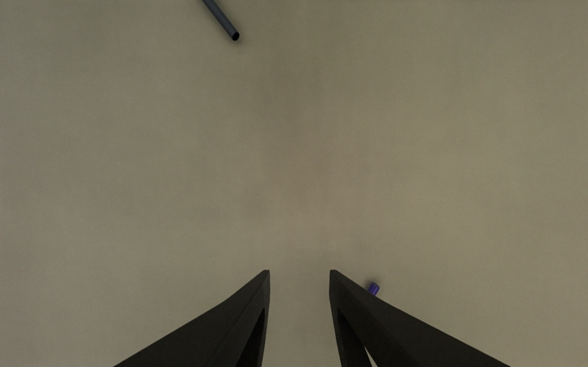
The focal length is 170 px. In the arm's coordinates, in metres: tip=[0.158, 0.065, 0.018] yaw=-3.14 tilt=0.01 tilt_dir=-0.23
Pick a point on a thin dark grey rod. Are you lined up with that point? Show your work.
Thin dark grey rod: at (225, 19)
Spot straight below the gripper: (298, 238)
Offset right in the picture: about -0.043 m
Offset up in the picture: about 0.136 m
Picture right, in the arm's axes = (cos(yaw), sin(yaw)) = (cos(-3.14), sin(-3.14)) = (-1.000, -0.002)
Picture up, in the arm's axes = (-sin(yaw), cos(yaw)) = (0.002, -1.000)
Move = offset right * picture right + offset up * picture up = -0.043 * (-1.000, -0.002) + 0.136 * (0.002, -1.000) = (0.043, -0.136) m
Goal = tip + move = (0.158, 0.065) + (0.043, -0.136) = (0.201, -0.071) m
Length of the move = sqrt(0.043^2 + (-0.136)^2) = 0.143 m
Lined up (within 0.02 m)? 0.143 >= 0.02, so no
